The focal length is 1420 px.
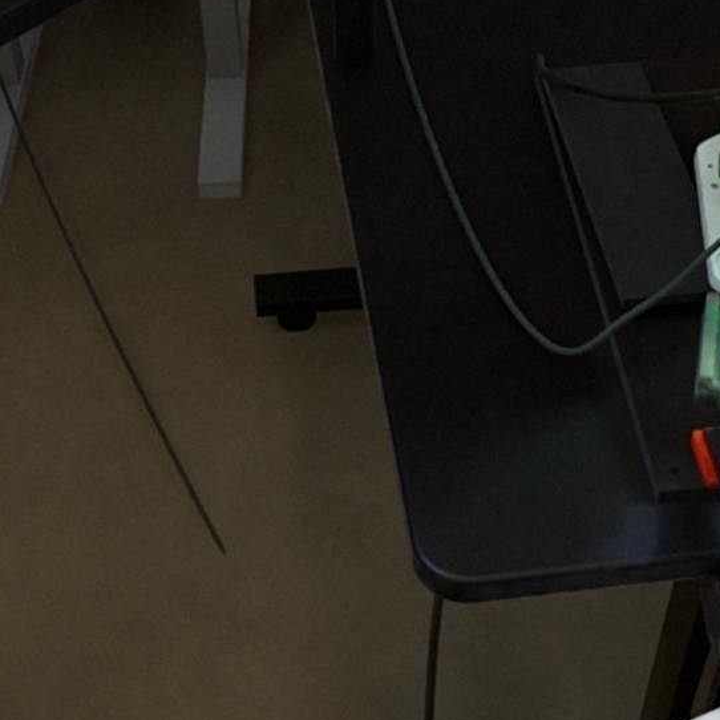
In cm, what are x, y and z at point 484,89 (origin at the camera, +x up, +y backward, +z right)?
(22.7, -118.8, 10.4)

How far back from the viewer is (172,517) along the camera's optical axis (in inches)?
75.62

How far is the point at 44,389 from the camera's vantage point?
208.4 cm

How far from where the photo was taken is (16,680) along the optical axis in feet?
5.752

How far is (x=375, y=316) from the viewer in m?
1.004

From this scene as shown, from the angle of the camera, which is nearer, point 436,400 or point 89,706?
point 436,400

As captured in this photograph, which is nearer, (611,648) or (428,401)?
(428,401)

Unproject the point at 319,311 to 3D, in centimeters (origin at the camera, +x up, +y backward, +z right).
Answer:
(7.2, -210.1, -6.0)

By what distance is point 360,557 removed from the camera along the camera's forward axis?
187.1cm

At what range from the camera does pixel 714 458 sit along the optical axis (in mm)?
868

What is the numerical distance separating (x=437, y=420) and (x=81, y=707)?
961 millimetres

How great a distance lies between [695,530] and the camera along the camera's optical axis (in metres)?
0.871

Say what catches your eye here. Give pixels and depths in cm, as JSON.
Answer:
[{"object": "cords", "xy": [517, 312], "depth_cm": 98.7}]

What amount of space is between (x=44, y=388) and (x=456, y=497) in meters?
1.305

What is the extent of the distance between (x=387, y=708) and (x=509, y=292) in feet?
2.776

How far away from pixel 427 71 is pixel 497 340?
1.064 feet

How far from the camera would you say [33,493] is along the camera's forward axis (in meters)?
1.953

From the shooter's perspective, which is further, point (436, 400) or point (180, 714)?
point (180, 714)
